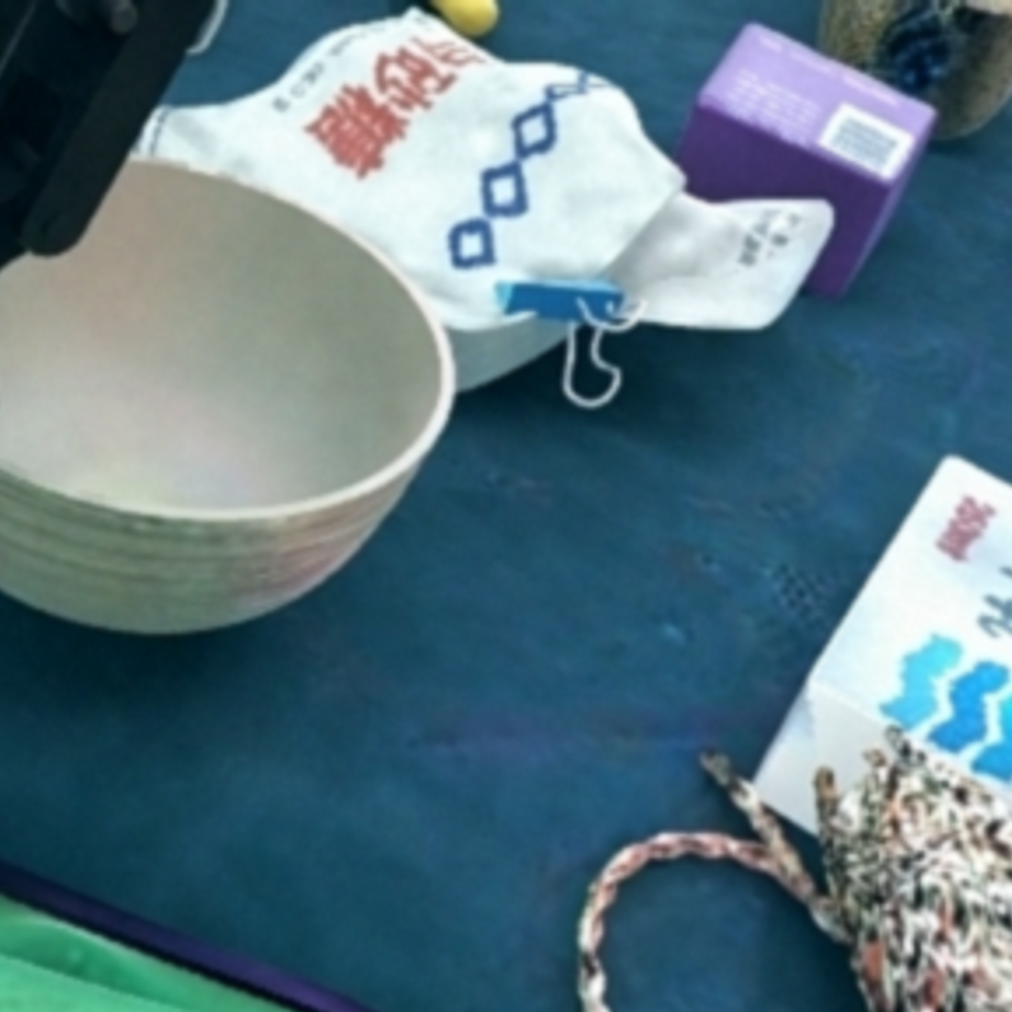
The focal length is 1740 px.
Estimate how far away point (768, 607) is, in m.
0.444
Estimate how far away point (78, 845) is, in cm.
33.7
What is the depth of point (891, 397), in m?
0.531
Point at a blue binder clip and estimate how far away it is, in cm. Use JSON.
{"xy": [562, 302], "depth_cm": 44.4}
